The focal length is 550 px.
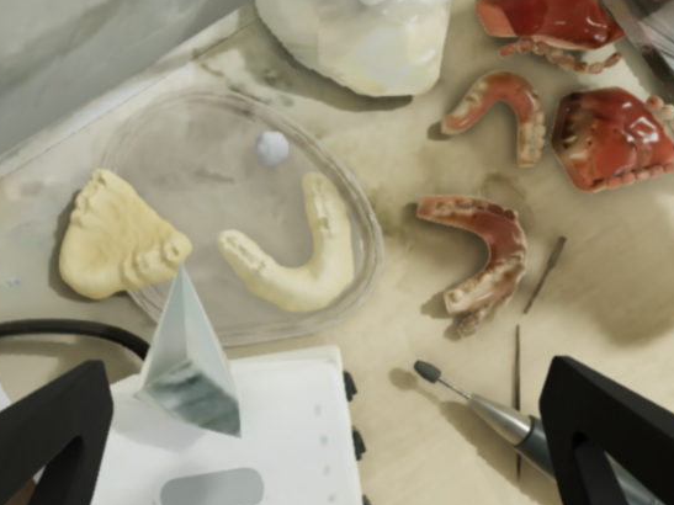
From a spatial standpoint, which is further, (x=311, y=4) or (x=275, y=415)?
(x=311, y=4)

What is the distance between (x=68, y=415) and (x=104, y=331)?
0.554 feet

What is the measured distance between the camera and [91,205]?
0.266 m

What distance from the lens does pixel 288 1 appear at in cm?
27.4

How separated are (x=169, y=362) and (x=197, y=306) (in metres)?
0.033

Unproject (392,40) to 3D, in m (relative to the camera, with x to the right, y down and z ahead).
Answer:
(0.025, -0.098, 0.261)

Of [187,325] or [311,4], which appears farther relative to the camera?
[311,4]

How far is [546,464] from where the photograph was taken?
0.266 meters

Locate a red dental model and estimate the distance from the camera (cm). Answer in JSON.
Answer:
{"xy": [555, 16], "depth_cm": 28.0}

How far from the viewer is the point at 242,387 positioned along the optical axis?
203mm

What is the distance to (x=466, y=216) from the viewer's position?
283 millimetres

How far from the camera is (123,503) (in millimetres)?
198

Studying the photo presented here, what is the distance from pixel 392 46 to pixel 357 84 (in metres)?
0.029

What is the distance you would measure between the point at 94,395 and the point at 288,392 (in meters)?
0.107

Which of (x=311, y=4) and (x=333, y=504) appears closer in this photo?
(x=333, y=504)

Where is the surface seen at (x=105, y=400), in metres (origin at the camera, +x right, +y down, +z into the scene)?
(-0.047, 0.030, 0.109)

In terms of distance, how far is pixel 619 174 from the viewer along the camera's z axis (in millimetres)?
287

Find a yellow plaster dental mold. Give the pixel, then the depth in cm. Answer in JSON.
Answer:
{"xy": [105, 230], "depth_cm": 27.7}

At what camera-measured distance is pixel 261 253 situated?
27.5cm
